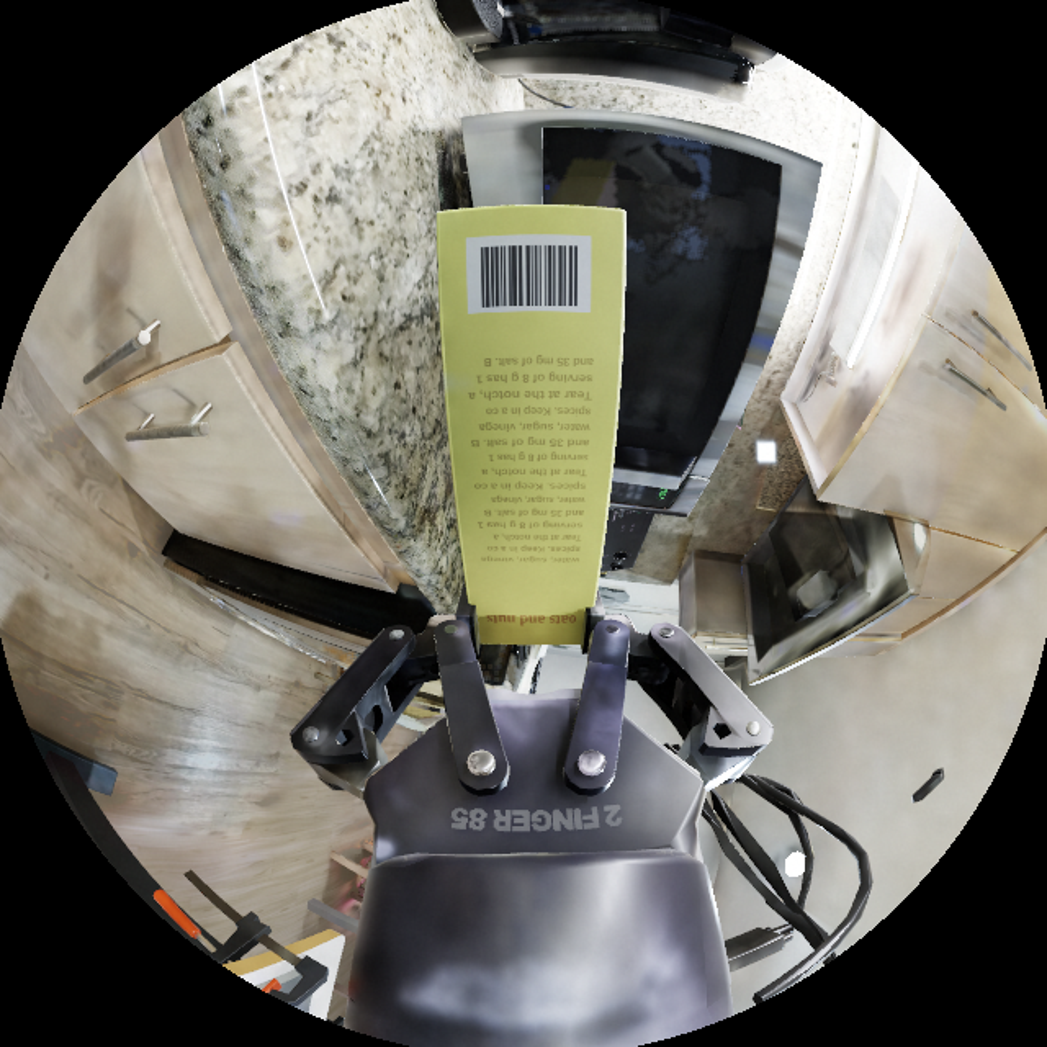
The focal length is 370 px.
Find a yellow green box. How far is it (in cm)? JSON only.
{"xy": [501, 326], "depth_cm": 8.5}
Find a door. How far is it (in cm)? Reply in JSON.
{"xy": [910, 449], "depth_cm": 36.7}
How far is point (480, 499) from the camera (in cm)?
11.2
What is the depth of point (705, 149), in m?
0.135
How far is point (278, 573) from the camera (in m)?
0.551
